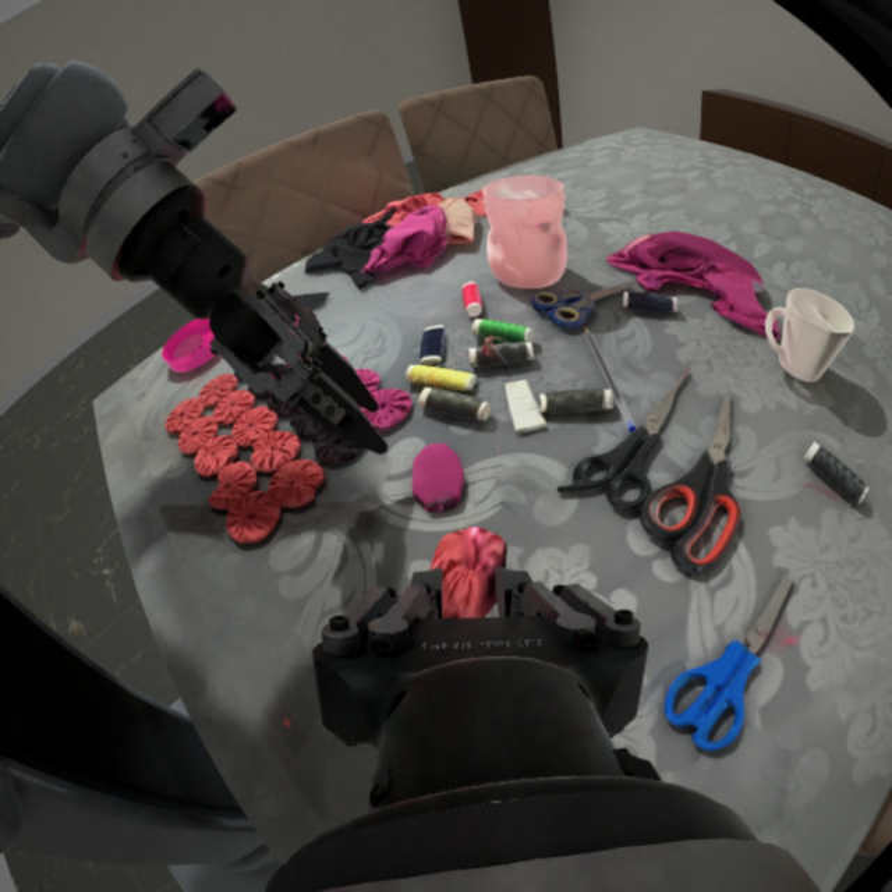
gap between jaw tips and the olive grey thread spool at pixel (601, 396)? -> approximately 196 millimeters
What lateral correction lines the TCP up with the pink jar at pixel (517, 205)? -> right: 61 millimeters
How far is the crumpled magenta fabric at pixel (725, 278) from my fingertips? -> approximately 444 millimeters
How should the TCP move, along its own three axes, to reach the white mug? -> right: 313 millimeters, up: 149 millimeters and forward: 88 millimeters
Which way, up or down in its own camera frame, should the end effector shift to point directly at the pink jar at pixel (517, 205)? -> up
How far away from the viewer does the pink jar at pixel (517, 205) sit? -> approximately 411 millimeters
